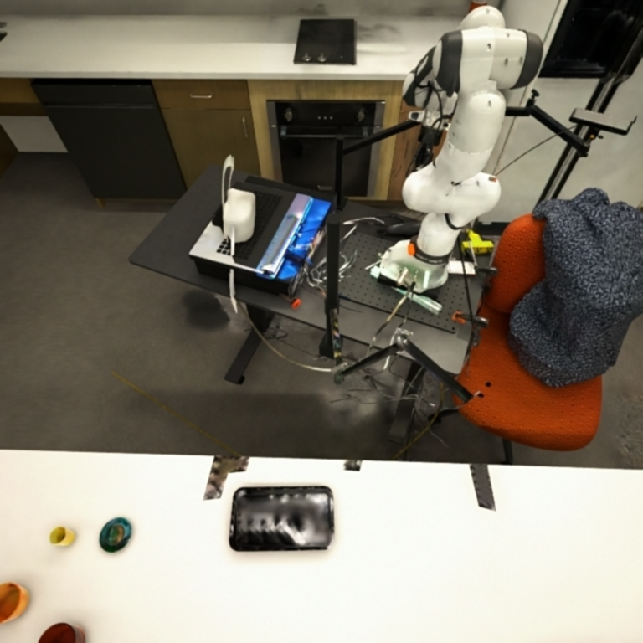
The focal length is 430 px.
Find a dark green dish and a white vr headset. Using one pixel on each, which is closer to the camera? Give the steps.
Dark green dish: at (110, 539), depth ≈ 98.9 cm
White vr headset: at (243, 225), depth ≈ 137.3 cm
Compare the depths: 98.9 < 137.3
Closer: dark green dish
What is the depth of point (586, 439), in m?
1.44
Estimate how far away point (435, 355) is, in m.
1.32
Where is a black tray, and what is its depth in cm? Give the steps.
Pixel: (260, 524)
Edge pixels: (231, 519), (333, 517)
Size in pixels = sqrt((333 - 231)^2 + (519 - 517)^2) = 102 px
Actual size ≈ 24.2 cm
Depth = focal length * actual size / size in pixels = 430 * 24.2 / 102 = 102.0 cm
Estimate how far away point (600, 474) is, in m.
1.09
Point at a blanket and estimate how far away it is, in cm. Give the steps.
Pixel: (583, 332)
Edge pixels: (561, 386), (603, 190)
Size in pixels = sqrt((603 - 561)^2 + (386 - 190)^2) = 200 px
Actual size ≈ 65.9 cm
Depth = focal length * actual size / size in pixels = 430 * 65.9 / 200 = 141.7 cm
